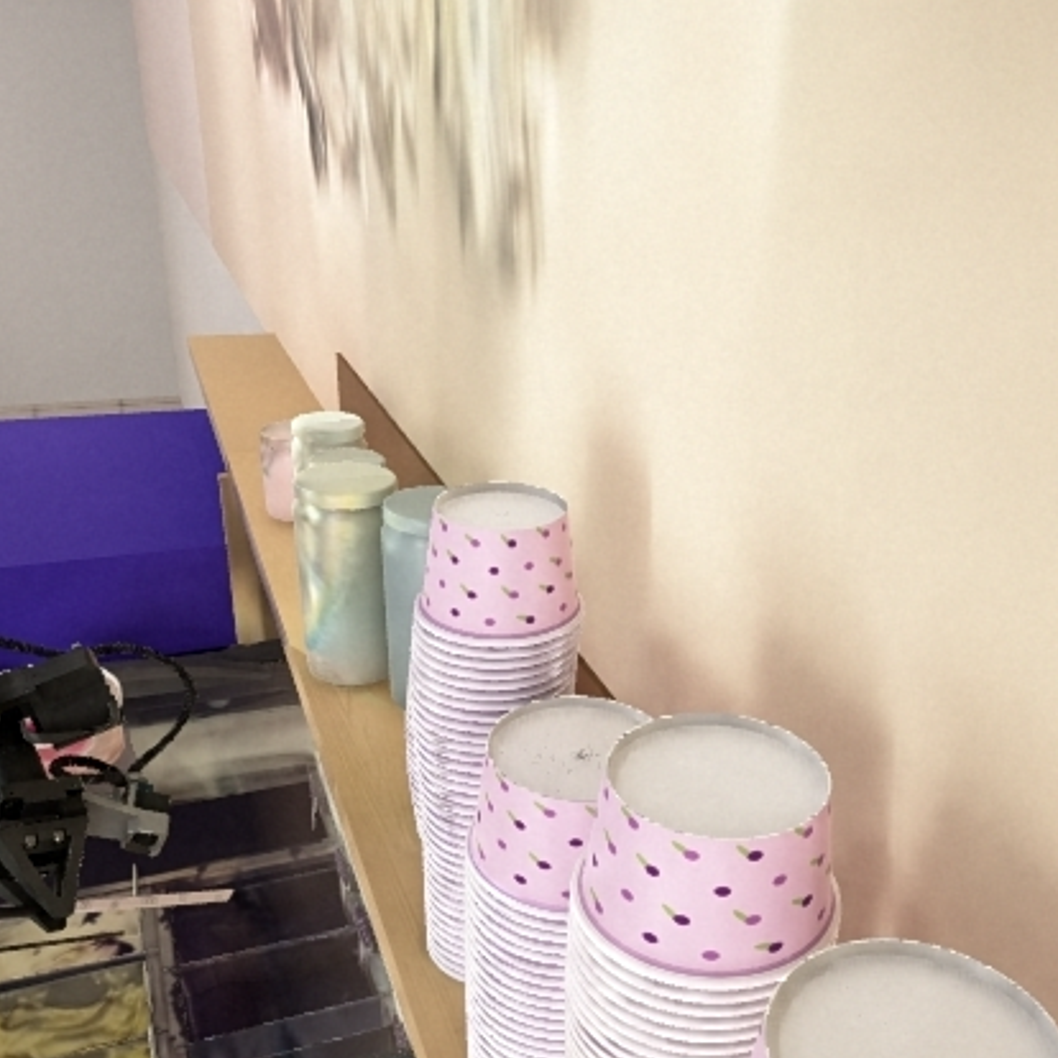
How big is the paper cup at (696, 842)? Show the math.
True size ≈ 9.8 cm
Edges: (590, 842), (829, 842)
Apparent size = 829 - 590 = 239 px
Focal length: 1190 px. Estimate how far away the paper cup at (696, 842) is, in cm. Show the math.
Depth = focal length · true size / apparent size = 1190 · 9.8 / 239 = 48.8 cm
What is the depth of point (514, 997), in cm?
61.4
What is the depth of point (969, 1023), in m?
0.380
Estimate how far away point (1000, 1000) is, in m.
0.390
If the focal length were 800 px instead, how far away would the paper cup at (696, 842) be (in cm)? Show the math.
Depth = focal length · true size / apparent size = 800 · 9.8 / 239 = 32.8 cm
